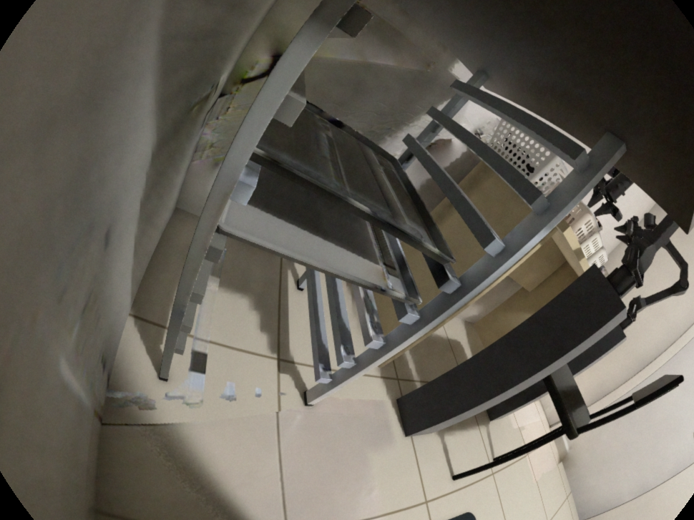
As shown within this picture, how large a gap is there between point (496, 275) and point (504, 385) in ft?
1.33

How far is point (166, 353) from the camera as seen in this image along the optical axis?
42.2cm

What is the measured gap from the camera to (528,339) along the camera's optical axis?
596 millimetres

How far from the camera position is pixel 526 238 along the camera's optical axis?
355 mm

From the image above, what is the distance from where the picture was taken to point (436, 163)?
0.52m

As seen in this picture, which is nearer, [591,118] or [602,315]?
[591,118]

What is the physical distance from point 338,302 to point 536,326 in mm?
505

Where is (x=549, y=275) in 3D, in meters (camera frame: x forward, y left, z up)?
(1.348, -1.171, -0.090)

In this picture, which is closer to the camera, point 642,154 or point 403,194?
point 642,154

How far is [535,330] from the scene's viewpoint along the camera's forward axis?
0.59 meters

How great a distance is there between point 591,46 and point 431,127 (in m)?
0.50

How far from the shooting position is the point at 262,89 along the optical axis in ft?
0.59

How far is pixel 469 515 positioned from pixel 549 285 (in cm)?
126.1

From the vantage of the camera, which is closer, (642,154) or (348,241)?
(642,154)

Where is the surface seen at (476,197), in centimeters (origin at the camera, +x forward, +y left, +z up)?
(83.1, -41.6, 20.3)

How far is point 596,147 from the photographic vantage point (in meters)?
0.28

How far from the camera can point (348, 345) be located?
59.2 cm
